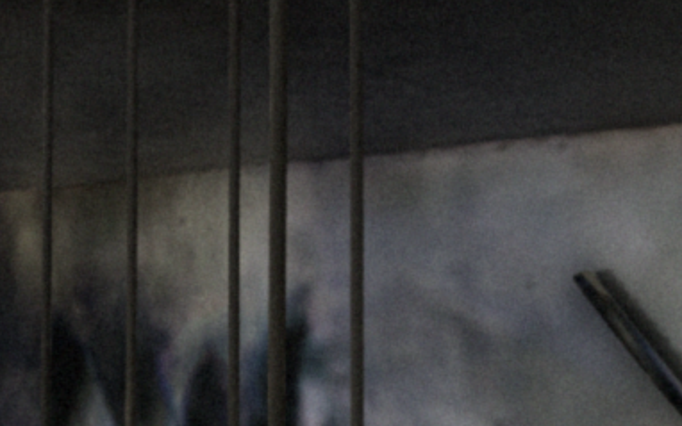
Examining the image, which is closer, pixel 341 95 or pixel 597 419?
pixel 341 95

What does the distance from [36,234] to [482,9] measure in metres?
0.422

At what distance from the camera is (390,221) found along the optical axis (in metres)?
0.445

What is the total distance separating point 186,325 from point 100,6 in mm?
295

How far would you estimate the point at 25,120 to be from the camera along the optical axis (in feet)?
1.282

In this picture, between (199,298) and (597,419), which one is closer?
(597,419)

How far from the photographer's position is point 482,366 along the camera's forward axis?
16.22 inches

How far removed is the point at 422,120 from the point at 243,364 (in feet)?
0.575

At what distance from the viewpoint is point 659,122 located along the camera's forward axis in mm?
371

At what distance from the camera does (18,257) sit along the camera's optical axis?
2.002 ft

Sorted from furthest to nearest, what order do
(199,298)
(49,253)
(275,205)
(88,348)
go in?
(88,348) → (199,298) → (49,253) → (275,205)

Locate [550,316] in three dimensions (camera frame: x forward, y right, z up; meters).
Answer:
(0.396, 0.080, -0.040)

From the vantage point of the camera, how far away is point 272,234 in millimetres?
96

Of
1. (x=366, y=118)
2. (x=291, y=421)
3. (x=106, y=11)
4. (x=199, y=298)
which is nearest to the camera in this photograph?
(x=106, y=11)

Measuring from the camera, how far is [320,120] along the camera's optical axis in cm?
38.0

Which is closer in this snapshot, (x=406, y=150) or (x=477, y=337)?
(x=477, y=337)

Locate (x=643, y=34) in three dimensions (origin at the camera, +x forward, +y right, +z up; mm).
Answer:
(261, 75, 44)

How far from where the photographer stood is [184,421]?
513 millimetres

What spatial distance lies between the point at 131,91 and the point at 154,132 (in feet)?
0.824

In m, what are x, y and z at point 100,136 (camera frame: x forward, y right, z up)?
(0.423, -0.100, 0.032)

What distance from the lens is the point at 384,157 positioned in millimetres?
449

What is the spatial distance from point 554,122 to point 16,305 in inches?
14.60

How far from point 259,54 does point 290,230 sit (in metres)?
0.200
